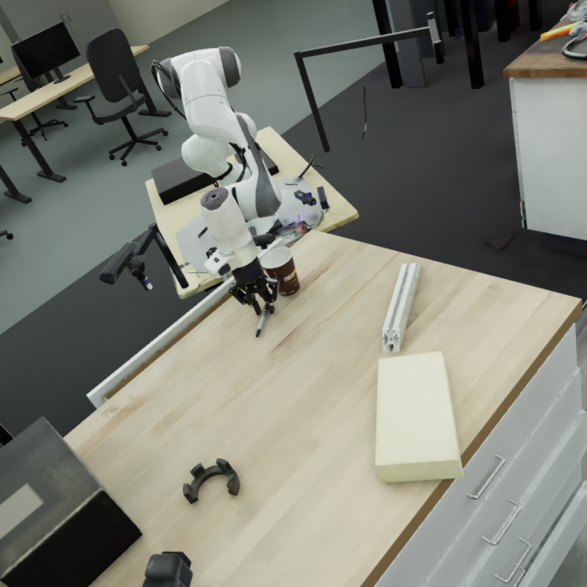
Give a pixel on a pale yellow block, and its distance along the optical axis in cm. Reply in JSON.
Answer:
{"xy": [420, 429], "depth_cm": 100.9}

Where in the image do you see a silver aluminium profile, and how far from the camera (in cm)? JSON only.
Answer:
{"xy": [390, 325], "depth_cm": 127.7}

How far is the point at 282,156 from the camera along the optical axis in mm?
2520

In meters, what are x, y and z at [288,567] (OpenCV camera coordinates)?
(-0.008, 0.451, 0.946)

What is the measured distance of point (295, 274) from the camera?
1.515 meters

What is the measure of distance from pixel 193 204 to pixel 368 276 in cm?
117.4

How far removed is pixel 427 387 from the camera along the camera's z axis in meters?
1.076

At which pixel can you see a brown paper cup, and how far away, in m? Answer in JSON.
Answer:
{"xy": [276, 262], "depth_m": 1.550}

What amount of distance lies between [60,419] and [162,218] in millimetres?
1211

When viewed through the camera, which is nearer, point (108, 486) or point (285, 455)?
point (285, 455)

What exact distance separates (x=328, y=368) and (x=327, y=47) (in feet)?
4.222

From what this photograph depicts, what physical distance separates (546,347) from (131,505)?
2.899 feet

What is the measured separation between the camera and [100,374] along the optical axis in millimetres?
3054

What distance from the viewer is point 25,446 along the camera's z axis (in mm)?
1160

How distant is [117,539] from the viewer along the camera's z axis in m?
1.052

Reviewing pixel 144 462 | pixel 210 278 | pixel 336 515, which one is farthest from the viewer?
pixel 210 278

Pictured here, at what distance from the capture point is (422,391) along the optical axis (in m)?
1.072

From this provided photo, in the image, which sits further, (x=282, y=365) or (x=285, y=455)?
(x=282, y=365)

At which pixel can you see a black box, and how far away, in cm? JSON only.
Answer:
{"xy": [17, 494], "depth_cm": 105.9}

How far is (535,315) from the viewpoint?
120.1 centimetres

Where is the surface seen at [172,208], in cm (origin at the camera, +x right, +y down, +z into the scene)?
(-51.8, -36.2, 246.3)
